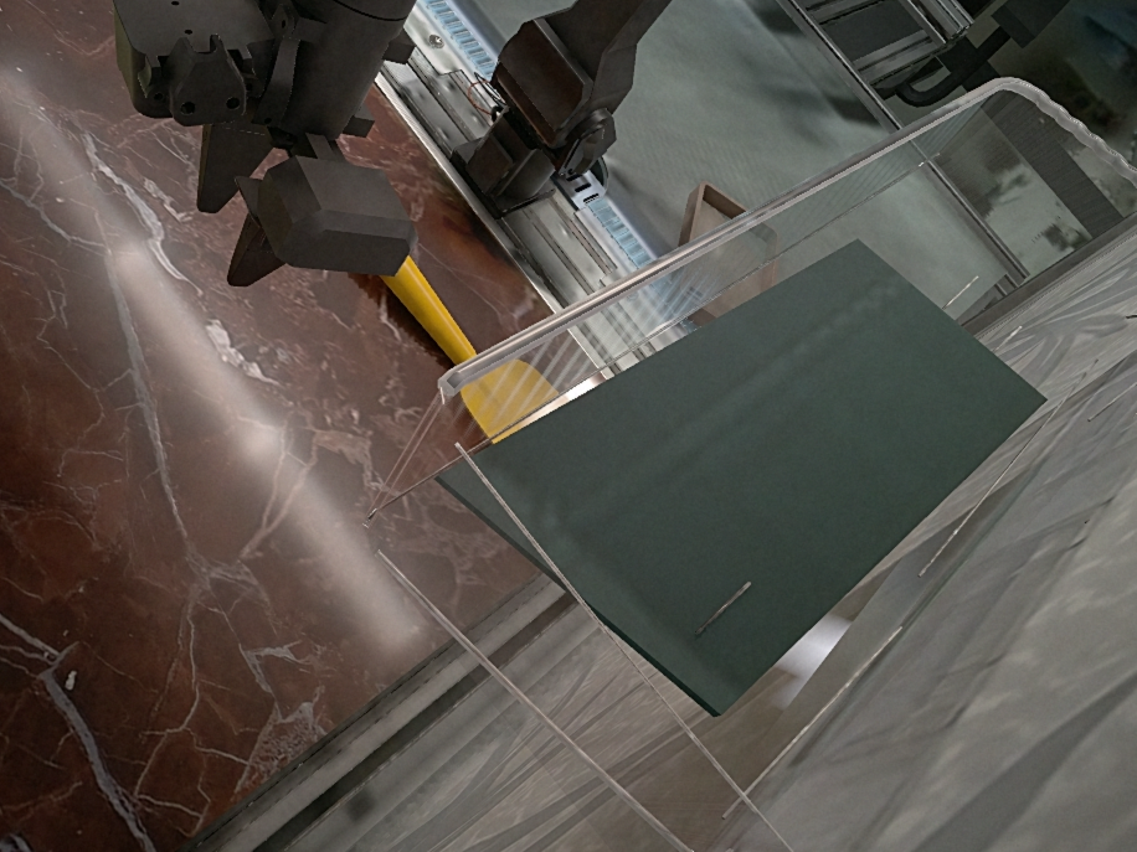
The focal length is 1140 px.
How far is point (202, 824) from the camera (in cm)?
53.6
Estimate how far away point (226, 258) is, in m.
0.703
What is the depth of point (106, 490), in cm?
59.3
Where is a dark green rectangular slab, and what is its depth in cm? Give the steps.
Pixel: (823, 408)
Opposite edges: (666, 347), (877, 565)
Size in the image = sqrt((877 - 666)**2 + (565 - 347)**2) = 303 px
Physical size ~ 9.3 cm
Distance from the camera = focal length * physical size / size in the image = 1140 * 9.3 / 303 = 35.0 cm
